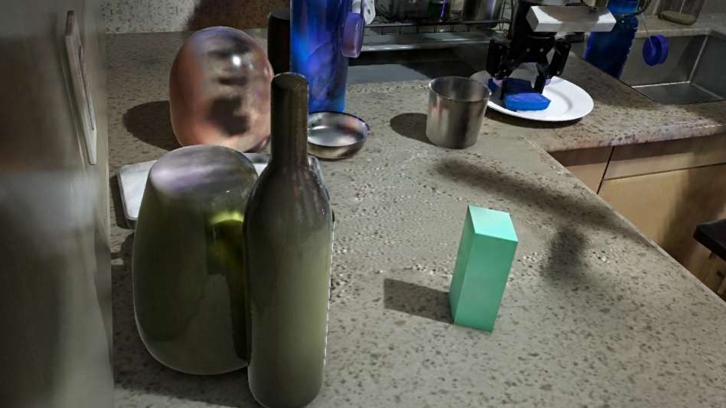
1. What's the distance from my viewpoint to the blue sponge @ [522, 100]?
Its depth is about 102.4 centimetres.
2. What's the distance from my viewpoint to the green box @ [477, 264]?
Its depth is about 55.6 centimetres.
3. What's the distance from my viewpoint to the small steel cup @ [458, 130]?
Its depth is about 89.0 centimetres.
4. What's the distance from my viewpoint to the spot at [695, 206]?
Its depth is about 122.9 centimetres.
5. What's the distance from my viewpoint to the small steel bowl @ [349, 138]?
Its depth is about 91.2 centimetres.
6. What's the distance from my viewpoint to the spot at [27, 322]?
Its depth is about 24.3 centimetres.
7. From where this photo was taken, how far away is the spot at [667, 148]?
I'd say 109.9 centimetres.
